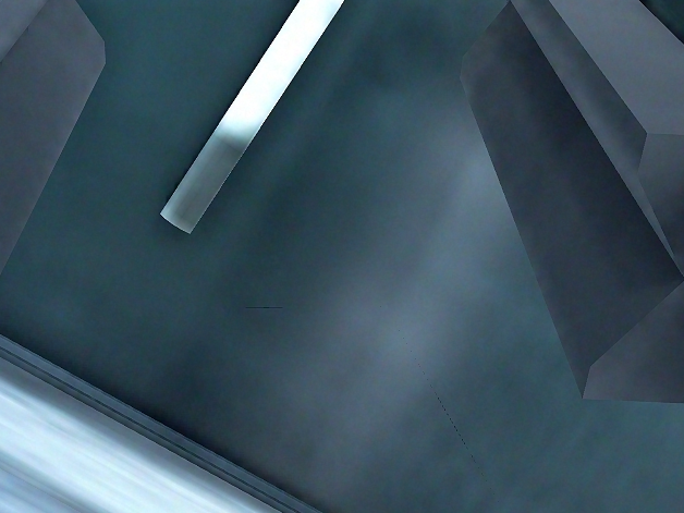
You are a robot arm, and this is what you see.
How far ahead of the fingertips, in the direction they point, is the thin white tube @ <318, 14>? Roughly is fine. Around 1 centimetre to go.
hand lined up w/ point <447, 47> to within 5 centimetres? Yep.
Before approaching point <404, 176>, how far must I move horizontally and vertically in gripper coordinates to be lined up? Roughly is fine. Shift 2 centimetres right and 3 centimetres down.
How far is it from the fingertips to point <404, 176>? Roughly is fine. Close to 3 centimetres.
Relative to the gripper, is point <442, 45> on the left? Nope.
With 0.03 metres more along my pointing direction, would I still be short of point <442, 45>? Nope.
